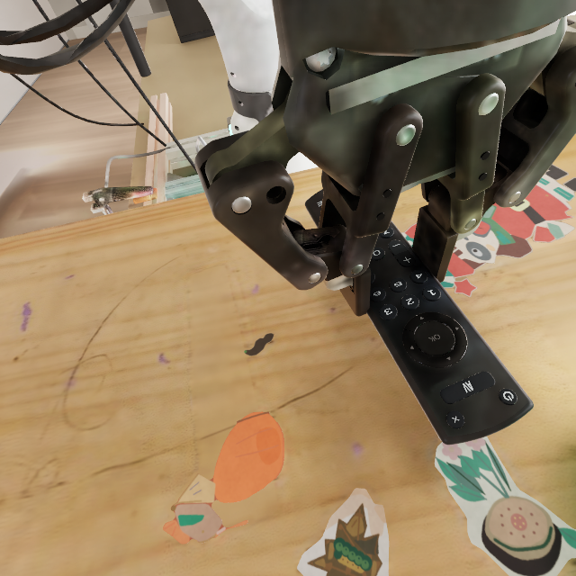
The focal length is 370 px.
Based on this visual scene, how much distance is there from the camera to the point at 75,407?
0.221 metres

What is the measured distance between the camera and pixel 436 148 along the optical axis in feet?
0.375

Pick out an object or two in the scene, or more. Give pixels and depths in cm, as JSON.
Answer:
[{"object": "black remote control", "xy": [449, 364], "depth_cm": 15.2}]

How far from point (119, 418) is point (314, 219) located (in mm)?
163

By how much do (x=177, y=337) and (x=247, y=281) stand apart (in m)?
0.061

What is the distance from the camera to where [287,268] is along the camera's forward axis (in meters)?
0.128

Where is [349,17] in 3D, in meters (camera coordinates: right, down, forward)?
(0.011, -0.050, 0.068)

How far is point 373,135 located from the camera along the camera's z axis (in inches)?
4.03

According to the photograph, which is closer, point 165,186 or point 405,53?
point 405,53

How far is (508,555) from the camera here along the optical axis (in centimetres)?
15.4

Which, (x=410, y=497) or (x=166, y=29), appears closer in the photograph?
(x=410, y=497)

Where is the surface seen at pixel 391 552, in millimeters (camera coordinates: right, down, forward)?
(45, 115, 160)

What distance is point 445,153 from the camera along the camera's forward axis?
118 millimetres

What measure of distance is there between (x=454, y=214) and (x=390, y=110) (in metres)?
0.062

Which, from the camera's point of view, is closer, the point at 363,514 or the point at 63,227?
the point at 363,514

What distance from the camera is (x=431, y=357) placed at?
155mm

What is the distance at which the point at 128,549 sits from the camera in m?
0.174

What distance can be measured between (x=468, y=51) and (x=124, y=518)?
23.2 cm
